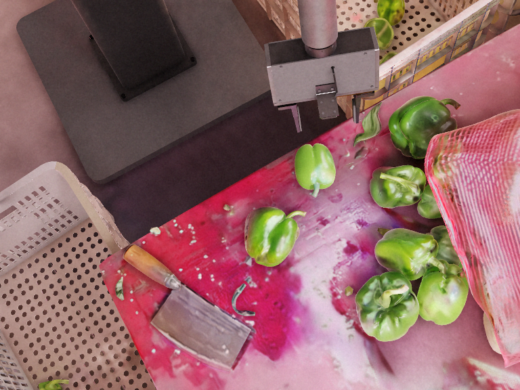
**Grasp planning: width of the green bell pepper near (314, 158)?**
6.5 centimeters.

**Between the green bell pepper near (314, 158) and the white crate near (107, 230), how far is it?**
40.5 centimeters.

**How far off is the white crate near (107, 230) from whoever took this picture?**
130.0 centimeters.

